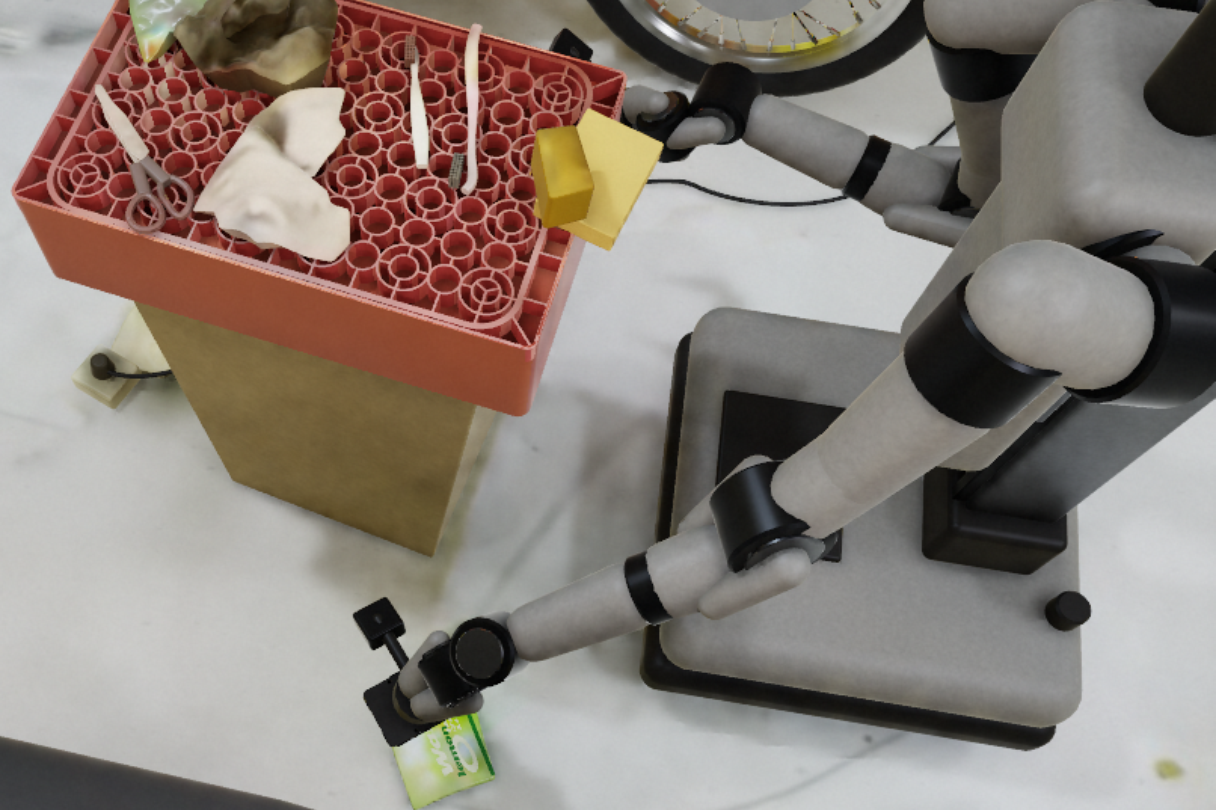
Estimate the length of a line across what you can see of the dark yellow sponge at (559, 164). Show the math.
True size ≈ 7.5 cm
Endpoints: (552, 128), (571, 222)
Size in the image = √((571 - 552)² + (222 - 128)²) = 96 px
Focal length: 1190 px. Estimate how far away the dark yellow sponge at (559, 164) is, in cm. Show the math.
Distance from the camera = focal length × true size / size in the image = 1190 × 7.5 / 96 = 93.0 cm
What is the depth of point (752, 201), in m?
1.776
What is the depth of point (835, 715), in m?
1.418
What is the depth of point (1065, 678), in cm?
132.0
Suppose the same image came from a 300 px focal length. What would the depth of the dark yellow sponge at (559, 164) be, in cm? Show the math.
Distance from the camera = focal length × true size / size in the image = 300 × 7.5 / 96 = 23.4 cm
